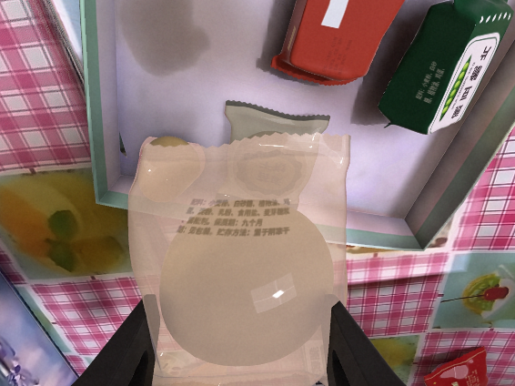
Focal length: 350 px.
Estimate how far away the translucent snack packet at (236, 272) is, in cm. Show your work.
Real size ≈ 6.0 cm
Opposite edges: (133, 272), (346, 272)
Apparent size = 346 - 133 = 213 px
Distance from the camera = focal length * real size / apparent size = 350 * 6.0 / 213 = 9.9 cm
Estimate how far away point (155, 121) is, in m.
0.227
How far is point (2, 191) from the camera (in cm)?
26.2
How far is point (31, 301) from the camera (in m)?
0.340
